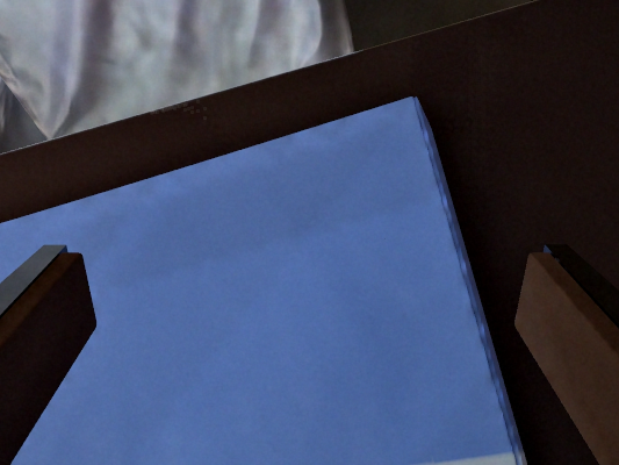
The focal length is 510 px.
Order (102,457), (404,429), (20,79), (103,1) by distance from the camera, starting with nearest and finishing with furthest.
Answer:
1. (404,429)
2. (102,457)
3. (103,1)
4. (20,79)

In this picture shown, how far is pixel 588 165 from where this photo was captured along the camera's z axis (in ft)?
0.519

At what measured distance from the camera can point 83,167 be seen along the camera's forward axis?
206 mm

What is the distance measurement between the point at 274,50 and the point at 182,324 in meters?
0.488

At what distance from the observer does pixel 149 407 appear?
14.4 cm

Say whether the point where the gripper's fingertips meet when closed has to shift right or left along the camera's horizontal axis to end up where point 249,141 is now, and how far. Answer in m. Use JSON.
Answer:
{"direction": "left", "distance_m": 0.022}

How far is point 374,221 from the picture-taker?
0.145 metres

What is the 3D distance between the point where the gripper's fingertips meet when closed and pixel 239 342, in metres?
0.061

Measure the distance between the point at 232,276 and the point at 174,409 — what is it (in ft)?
0.132

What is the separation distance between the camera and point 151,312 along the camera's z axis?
156mm

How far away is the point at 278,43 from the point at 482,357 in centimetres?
51.6

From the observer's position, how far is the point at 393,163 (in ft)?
0.492

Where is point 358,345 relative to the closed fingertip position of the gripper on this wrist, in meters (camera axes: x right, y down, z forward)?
(0.013, 0.019, 0.044)

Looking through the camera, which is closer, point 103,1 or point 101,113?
point 103,1

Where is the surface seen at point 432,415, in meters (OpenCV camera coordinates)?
(0.029, 0.043, 0.121)

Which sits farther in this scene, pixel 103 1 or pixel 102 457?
pixel 103 1

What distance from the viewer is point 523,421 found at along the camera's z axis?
135mm

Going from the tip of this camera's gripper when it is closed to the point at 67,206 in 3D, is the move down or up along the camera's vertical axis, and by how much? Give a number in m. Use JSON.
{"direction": "up", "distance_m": 0.019}

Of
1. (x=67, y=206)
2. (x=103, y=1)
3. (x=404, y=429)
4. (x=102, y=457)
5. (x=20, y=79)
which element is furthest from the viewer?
(x=20, y=79)

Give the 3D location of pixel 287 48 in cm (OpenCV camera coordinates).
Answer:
(-2.5, -20.5, 57.4)

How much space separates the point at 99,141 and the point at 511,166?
0.157 meters

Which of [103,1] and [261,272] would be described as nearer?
[261,272]

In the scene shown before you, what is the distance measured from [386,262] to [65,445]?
0.106 metres

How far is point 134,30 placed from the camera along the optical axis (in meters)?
0.538

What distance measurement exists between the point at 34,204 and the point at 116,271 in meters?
0.065

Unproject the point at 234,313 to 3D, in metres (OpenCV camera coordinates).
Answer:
(-0.022, 0.023, 0.147)

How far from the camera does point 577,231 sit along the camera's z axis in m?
0.151
